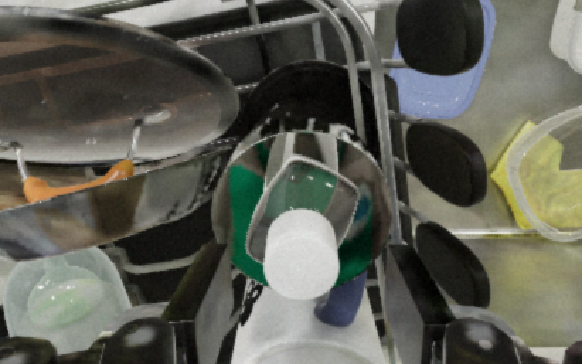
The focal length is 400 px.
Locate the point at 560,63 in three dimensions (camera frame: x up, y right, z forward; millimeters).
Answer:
(155, 350, 504)

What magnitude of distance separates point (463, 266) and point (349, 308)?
59mm

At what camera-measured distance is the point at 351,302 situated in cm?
18.3

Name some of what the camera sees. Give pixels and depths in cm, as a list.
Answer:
- shiny metal kitchenware [99, 215]: 15.3 cm

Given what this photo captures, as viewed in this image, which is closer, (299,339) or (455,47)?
(455,47)

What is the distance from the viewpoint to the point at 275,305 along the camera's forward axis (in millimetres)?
208

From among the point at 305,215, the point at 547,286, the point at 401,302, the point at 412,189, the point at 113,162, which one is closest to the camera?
the point at 401,302

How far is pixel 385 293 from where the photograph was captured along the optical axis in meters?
0.115

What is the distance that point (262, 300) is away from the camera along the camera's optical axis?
21.8cm

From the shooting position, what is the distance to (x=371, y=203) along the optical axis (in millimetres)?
179

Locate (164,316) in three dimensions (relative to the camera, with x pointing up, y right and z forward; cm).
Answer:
(-2.7, -2.5, 8.2)

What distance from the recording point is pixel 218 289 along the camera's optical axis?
102 millimetres

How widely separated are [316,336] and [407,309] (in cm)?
10.1

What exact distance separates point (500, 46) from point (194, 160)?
47.9 centimetres

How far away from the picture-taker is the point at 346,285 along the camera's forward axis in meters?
0.182

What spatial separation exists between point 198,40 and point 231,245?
0.404ft

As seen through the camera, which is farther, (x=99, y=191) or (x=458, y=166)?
(x=458, y=166)

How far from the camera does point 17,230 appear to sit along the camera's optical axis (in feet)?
0.481
